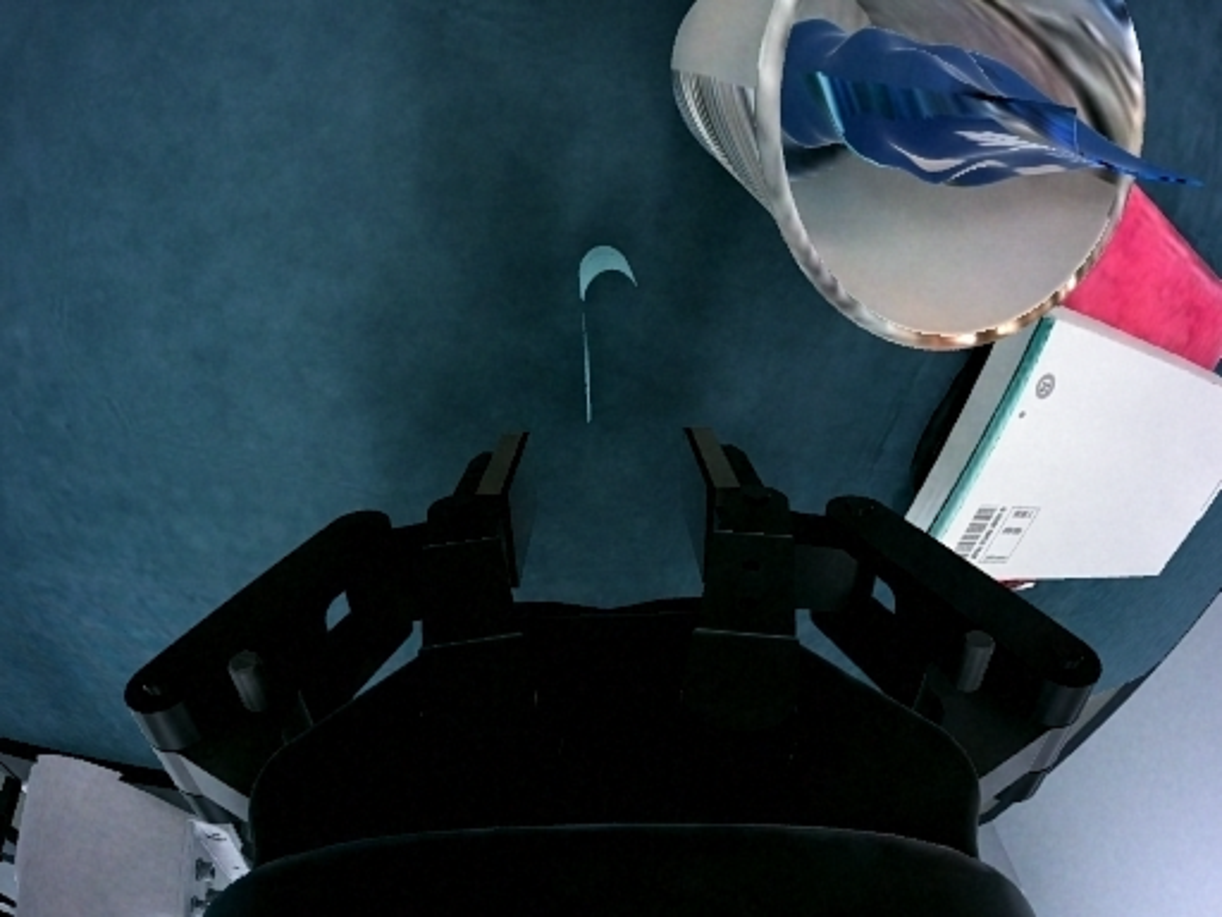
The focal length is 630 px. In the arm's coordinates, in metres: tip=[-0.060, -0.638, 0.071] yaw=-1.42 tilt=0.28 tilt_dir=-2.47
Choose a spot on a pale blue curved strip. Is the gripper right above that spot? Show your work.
Pale blue curved strip: pixel (590, 263)
Spot straight below the gripper: (589, 401)
Gap right in the picture: about 0.002 m
Gap up in the picture: about 0.042 m
Picture right, in the arm's axes = (cos(yaw), sin(yaw)) = (cos(-1.42), sin(-1.42)) = (0.150, -0.989)
Picture up, in the arm's axes = (-sin(yaw), cos(yaw)) = (0.989, 0.150)
Move = gap right * picture right + gap up * picture up = 0.002 * (0.150, -0.989) + 0.042 * (0.989, 0.150) = (0.042, 0.004) m
Goal = tip + move = (-0.060, -0.638) + (0.042, 0.004) = (-0.018, -0.634) m
Distance to move = sqrt(0.042^2 + 0.004^2) = 0.042 m
Lined up (within 0.02 m)? 0.042 >= 0.02, so no
